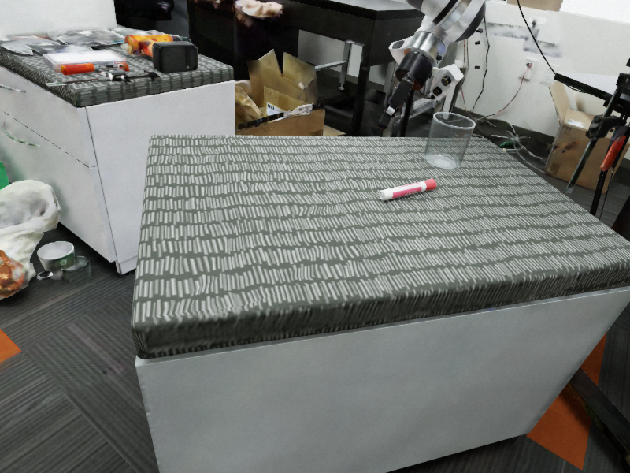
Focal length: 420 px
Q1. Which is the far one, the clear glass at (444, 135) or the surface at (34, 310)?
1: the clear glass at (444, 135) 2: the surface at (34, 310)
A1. 2: the surface at (34, 310)

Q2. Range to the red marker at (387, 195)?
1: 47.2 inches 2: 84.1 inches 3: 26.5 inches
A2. 3: 26.5 inches

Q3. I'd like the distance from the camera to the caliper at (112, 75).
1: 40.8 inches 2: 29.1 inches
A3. 1: 40.8 inches

